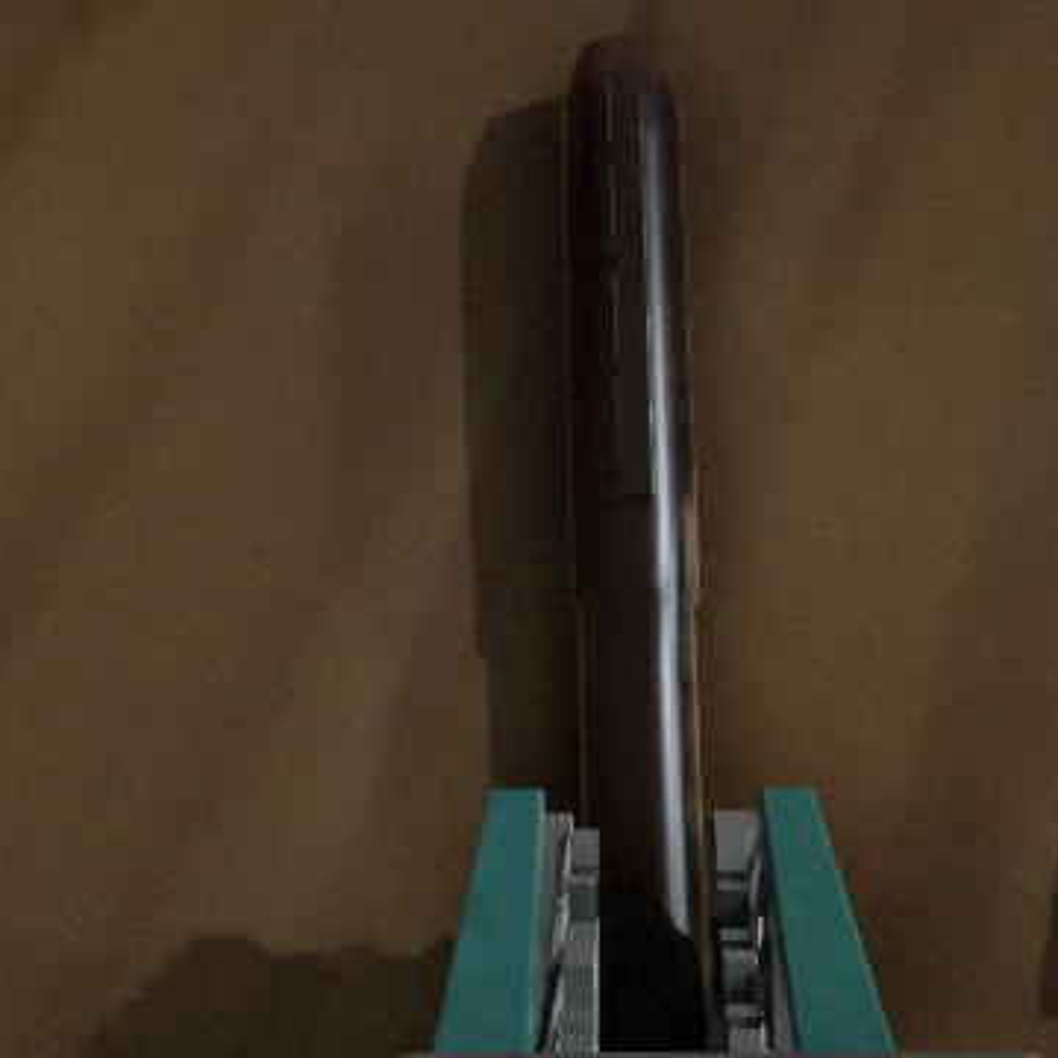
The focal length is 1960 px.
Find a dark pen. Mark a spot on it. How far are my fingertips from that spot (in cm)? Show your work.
Where the fingertips would meet: pixel (649, 936), depth ≈ 14.6 cm
Dark pen: pixel (612, 286), depth ≈ 16.6 cm
Forward = object depth − fingertip depth = 16.6 − 14.6 = 2.0 cm
Right of the fingertips ≈ -0.3 cm
Down from the fingertips ≈ -5.1 cm
Distance = √(forward² + right² + down²) = √(2.0² + (-0.3)² + (-5.1)²) = 5.5 cm
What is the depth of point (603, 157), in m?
0.169
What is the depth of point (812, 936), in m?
0.125
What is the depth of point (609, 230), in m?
0.167
